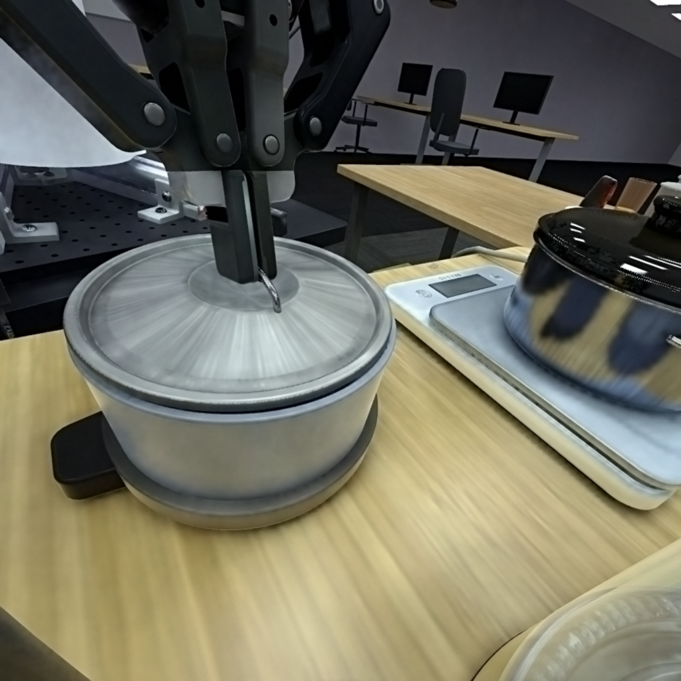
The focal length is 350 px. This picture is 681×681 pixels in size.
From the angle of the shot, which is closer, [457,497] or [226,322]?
[226,322]

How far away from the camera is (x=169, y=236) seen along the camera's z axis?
383 mm

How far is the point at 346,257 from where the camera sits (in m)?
1.372

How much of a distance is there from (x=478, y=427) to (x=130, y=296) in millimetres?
178

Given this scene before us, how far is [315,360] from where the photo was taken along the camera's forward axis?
0.118 meters

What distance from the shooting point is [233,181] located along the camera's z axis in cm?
11.0

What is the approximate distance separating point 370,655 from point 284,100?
0.194 m

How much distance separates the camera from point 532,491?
16.3 centimetres

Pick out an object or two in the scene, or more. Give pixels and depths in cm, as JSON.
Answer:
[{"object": "black lid", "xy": [644, 272], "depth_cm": 14.7}, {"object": "silver lid", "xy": [136, 325], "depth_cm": 11.7}]

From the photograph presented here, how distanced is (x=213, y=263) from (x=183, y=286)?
0.022m

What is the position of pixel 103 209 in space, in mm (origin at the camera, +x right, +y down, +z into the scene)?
(-283, -156, 414)

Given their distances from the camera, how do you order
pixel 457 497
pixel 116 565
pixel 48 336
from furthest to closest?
pixel 48 336 → pixel 457 497 → pixel 116 565

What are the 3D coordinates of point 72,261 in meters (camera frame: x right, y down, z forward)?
(-0.244, -0.072, 0.316)

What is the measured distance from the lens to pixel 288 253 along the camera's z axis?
0.590 feet

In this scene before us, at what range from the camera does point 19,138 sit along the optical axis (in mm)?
319

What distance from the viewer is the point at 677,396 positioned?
0.541ft

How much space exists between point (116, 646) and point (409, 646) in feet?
0.293

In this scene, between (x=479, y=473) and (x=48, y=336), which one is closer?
(x=479, y=473)
